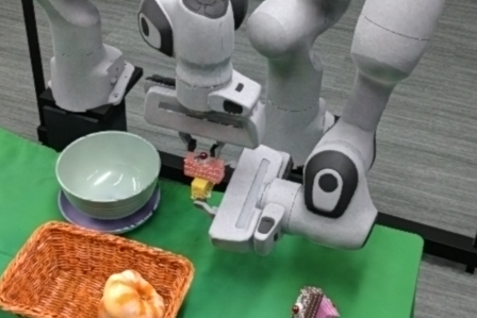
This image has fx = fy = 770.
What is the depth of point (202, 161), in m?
1.30
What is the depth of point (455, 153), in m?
2.75
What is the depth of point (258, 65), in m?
3.18
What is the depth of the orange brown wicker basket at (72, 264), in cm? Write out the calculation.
True span ≈ 29.5 cm
Opposite edges: (12, 261), (176, 313)
Span in the image = √((176 - 12)² + (313 - 261)²) = 172 px
Depth = focal length × true span / span in the image = 770 × 29.5 / 172 = 132.1 cm
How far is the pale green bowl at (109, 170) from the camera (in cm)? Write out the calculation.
True span ≈ 19.6 cm
Opposite edges: (56, 175), (158, 175)
Span in the image = 158 - 56 = 102 px
Depth = focal length × true span / span in the image = 770 × 19.6 / 102 = 148.0 cm
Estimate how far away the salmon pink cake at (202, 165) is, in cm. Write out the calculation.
True span ≈ 6.9 cm
Opposite edges: (184, 160), (223, 171)
Span in the image = √((223 - 184)² + (171 - 160)²) = 41 px
Depth = focal length × true span / span in the image = 770 × 6.9 / 41 = 129.6 cm
